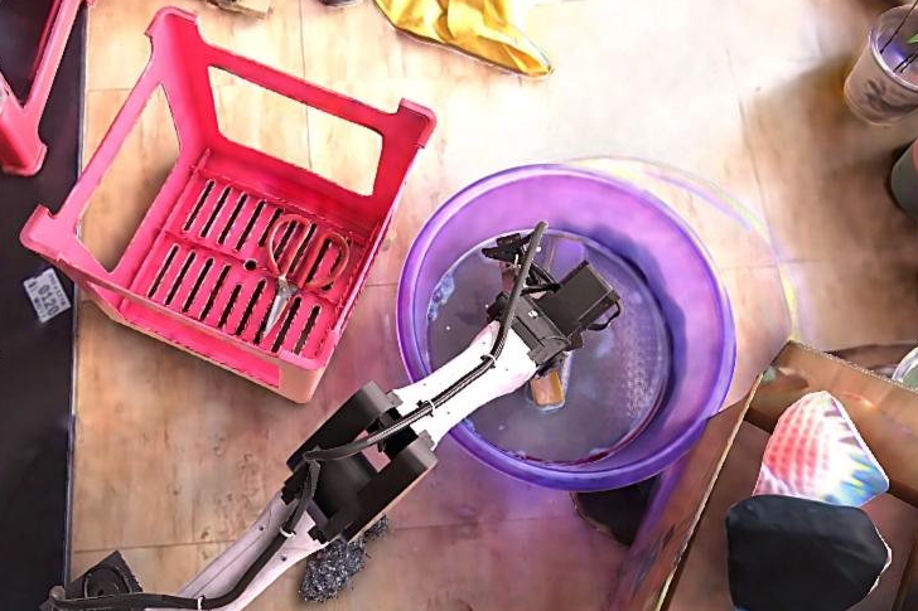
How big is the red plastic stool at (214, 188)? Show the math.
Physical span ≈ 32.5 cm
Edge pixels: (103, 138), (374, 260)
Apparent span = √((374 - 103)² + (260 - 138)²) = 297 px
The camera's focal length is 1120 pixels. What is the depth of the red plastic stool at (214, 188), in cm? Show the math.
Depth = focal length · physical span / apparent span = 1120 · 32.5 / 297 = 122.6 cm
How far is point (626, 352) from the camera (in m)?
1.371
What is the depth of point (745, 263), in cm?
145.5
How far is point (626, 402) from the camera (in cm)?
134.5
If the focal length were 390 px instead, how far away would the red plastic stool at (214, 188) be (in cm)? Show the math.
Depth = focal length · physical span / apparent span = 390 · 32.5 / 297 = 42.7 cm
